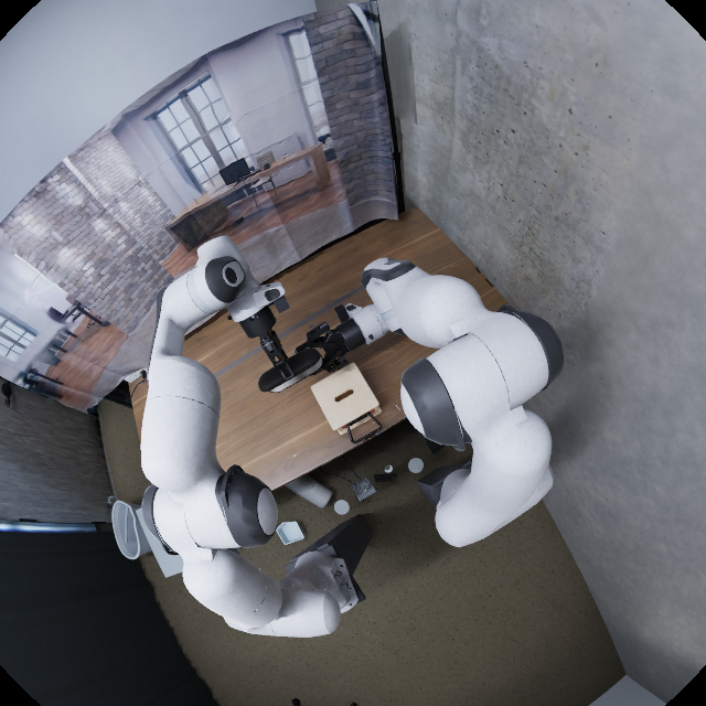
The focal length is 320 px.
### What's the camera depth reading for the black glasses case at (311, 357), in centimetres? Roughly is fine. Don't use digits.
seventy-two centimetres

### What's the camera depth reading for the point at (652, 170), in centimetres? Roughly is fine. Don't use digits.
thirty-three centimetres

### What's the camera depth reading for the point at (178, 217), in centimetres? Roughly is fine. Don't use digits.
seventy-six centimetres

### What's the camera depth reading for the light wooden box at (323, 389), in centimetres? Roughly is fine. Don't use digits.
ninety-three centimetres

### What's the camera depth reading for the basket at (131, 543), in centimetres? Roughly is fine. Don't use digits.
one hundred fifty-two centimetres

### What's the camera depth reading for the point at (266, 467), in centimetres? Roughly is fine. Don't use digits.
ninety-eight centimetres

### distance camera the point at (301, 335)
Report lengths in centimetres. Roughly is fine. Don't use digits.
one hundred thirteen centimetres

